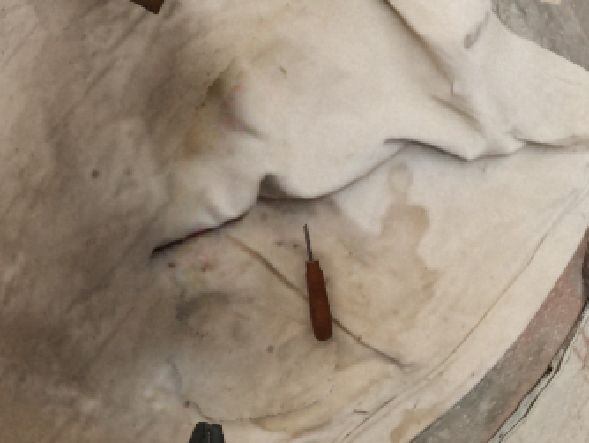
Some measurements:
Euclidean distance, fingertips → the spot at <485, 187>? (in metres)
0.277 metres

how far forward must the claw go to be level with the spot at <351, 71>
(in metres)
0.207 metres

How far are the tips of the gripper jaws from the spot at <475, 166>? (in metres)
0.265 metres

need to line the fingers up with the spot at <351, 71>, which way, left or right?
Right

